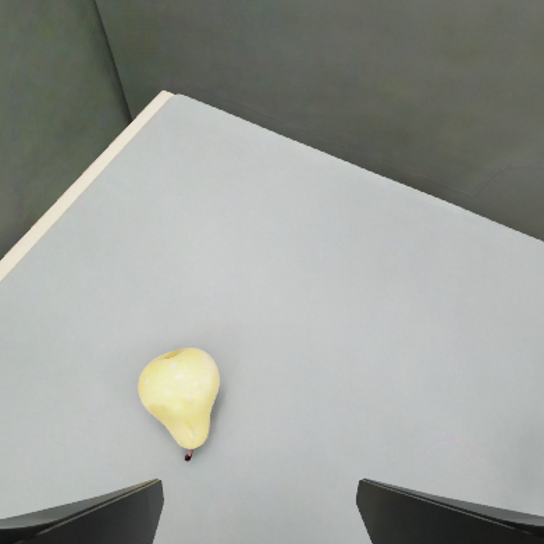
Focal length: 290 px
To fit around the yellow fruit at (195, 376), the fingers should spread 6.4 cm.
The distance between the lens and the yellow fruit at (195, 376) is 23.8 cm.
